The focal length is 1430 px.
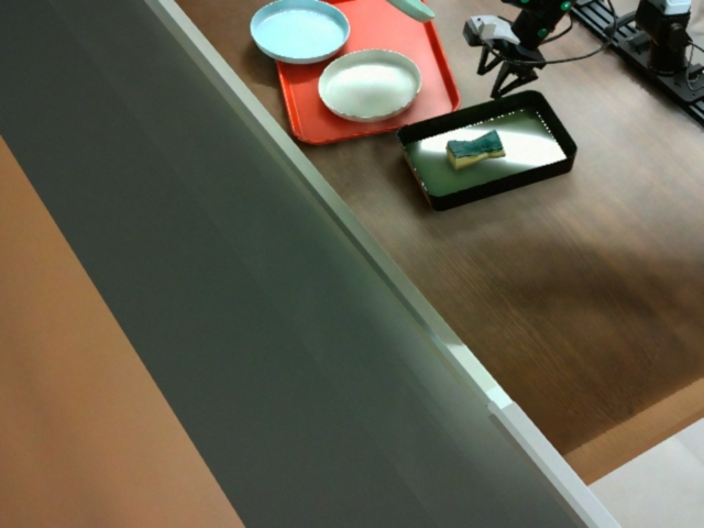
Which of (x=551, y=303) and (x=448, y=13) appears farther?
(x=448, y=13)

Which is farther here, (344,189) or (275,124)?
(344,189)

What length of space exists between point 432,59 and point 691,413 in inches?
34.73

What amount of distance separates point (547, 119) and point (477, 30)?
25.4 cm

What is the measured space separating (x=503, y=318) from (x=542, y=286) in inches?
3.49

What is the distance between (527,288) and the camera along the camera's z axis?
2.21 m

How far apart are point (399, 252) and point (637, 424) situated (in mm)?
488

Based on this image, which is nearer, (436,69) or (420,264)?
(420,264)

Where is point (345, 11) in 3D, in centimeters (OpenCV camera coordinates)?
(-1.2, -48.1, 271.5)

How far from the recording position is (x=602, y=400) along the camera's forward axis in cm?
205.2

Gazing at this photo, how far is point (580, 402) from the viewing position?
6.741ft

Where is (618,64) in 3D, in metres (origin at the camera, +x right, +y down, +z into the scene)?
(0.476, -0.356, 2.544)

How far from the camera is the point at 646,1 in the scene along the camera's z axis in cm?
238.5

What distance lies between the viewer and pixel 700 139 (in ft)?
7.86

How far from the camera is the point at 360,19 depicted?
2695mm

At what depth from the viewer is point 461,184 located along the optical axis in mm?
2360

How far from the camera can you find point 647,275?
2204mm
